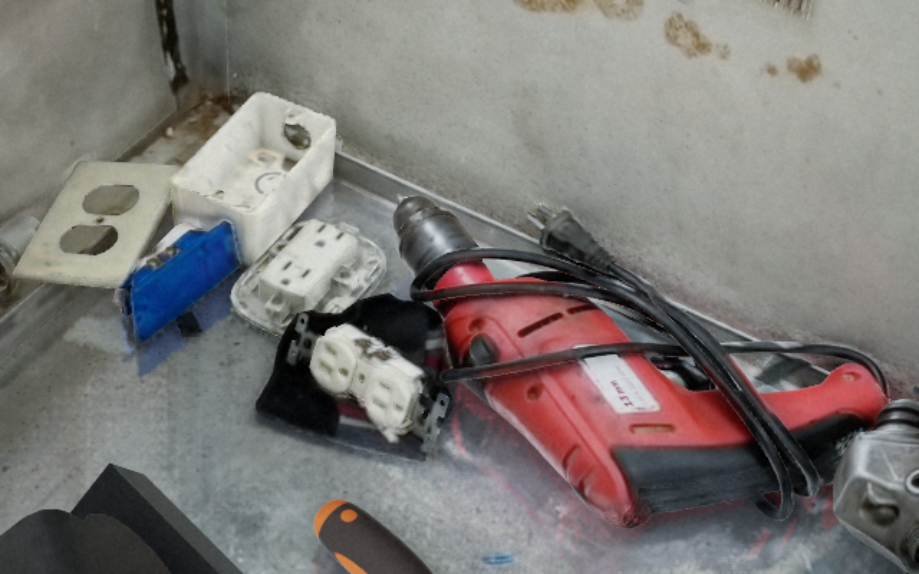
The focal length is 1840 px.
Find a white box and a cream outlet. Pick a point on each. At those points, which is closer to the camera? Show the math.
White box: at (250, 184), depth ≈ 118.5 cm
Cream outlet: at (341, 350), depth ≈ 103.7 cm
Compare the depths: 103.7 < 118.5
Closer to the camera: cream outlet
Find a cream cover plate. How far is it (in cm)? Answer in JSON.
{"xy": [92, 175], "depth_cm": 115.3}
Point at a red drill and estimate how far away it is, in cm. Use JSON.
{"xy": [530, 335], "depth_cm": 102.3}
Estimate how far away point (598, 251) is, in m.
1.103
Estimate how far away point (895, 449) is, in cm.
95.8
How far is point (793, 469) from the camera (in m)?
1.006
